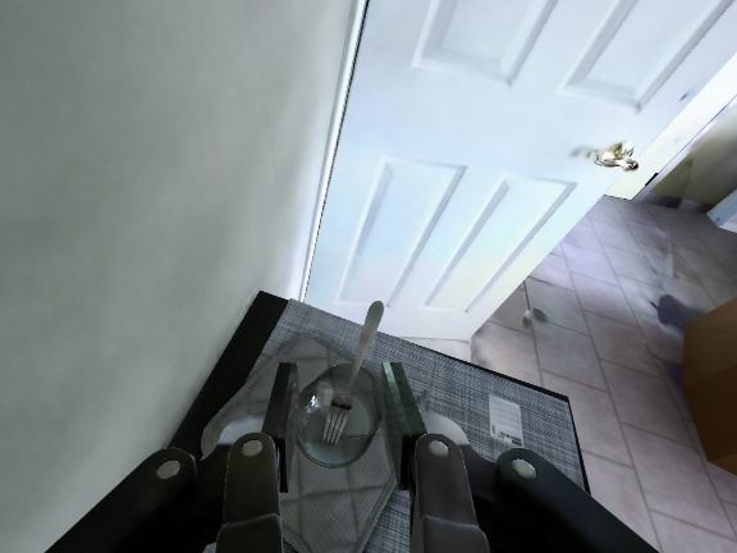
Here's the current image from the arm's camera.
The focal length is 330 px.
[INFO] 3D distance between the spot at <233, 423> and the silver fork @ <343, 402>: 11.2 inches
[INFO] far object the silver fork @ <343, 402> vs the spot at <553, 484>: The silver fork @ <343, 402>
[INFO] relative depth the spot at <310, 327> wrt the spot at <280, 453>: 15.8 inches
[INFO] camera range to the spot at <454, 393>: 19.1 inches
[INFO] estimated depth of the spot at <233, 423>: 3.8 inches
[INFO] the spot at <173, 533> z-depth: 2.9 inches
[INFO] the spot at <733, 421> camera range: 57.3 inches
[INFO] straight-line distance the spot at <553, 484> to the spot at <173, 533>: 3.6 inches
